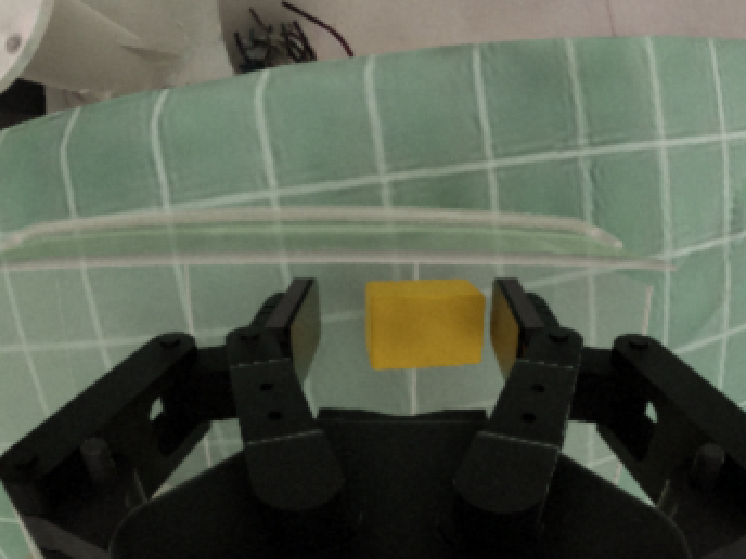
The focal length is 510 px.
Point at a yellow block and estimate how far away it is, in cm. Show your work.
Position in the image: (417, 315)
Endpoints: (366, 325), (483, 325)
Size in pixels = 483 − 366 = 117 px
Actual size ≈ 3.6 cm
Distance = focal length × actual size / size in pixels = 510 × 3.6 / 117 = 15.7 cm
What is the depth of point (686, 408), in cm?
7.7
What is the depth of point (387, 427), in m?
0.08
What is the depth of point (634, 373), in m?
0.09
